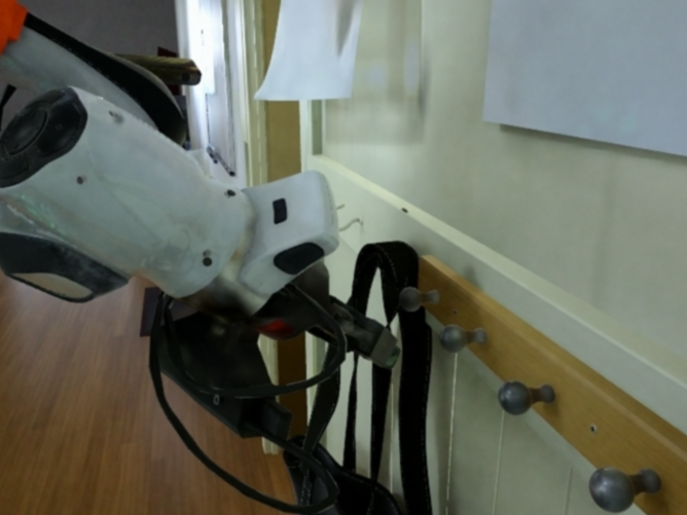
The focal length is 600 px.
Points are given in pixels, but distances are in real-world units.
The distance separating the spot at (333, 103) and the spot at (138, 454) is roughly 69 inches.
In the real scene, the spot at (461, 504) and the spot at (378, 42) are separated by 19 inches, point to point.
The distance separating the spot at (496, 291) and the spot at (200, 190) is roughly 8 inches.
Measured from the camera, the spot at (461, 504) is 22 inches away.
